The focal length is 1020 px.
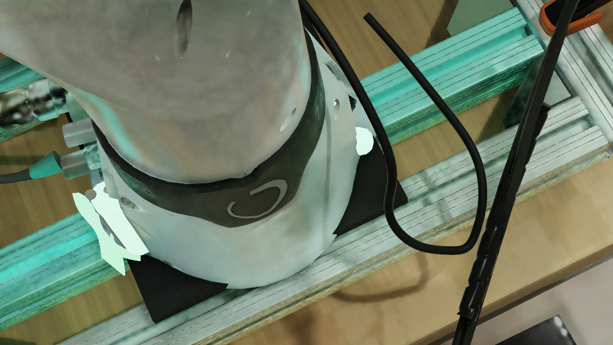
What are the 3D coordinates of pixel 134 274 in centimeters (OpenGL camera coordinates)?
(-10.4, -6.2, -61.9)

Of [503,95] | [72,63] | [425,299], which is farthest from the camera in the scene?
[503,95]

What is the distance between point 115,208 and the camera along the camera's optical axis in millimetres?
557

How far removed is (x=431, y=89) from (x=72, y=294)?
0.27m

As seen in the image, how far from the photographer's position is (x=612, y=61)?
25.59 inches

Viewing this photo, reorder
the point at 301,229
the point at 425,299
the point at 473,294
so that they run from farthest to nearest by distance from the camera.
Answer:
1. the point at 425,299
2. the point at 301,229
3. the point at 473,294

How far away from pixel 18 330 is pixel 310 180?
23.9 centimetres

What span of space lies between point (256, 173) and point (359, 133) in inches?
5.64

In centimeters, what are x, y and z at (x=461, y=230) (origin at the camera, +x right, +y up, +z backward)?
(9.9, -3.7, -65.6)

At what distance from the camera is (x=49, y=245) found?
0.64 metres

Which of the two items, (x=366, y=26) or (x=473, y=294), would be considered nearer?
(x=473, y=294)

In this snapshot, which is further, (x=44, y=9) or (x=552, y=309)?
(x=552, y=309)

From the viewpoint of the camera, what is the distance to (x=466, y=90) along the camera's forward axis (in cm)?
65.6

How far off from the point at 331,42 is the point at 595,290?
41.13 inches

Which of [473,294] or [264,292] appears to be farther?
[264,292]

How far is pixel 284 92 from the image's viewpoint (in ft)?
1.49

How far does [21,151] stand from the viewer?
0.71 meters

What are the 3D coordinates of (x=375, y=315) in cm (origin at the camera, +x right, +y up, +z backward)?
(4.4, -9.0, -64.4)

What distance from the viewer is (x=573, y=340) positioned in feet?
4.43

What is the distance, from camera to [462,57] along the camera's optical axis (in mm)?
672

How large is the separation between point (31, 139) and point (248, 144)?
298 mm

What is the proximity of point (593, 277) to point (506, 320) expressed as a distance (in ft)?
0.46

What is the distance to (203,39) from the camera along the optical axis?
0.41 metres
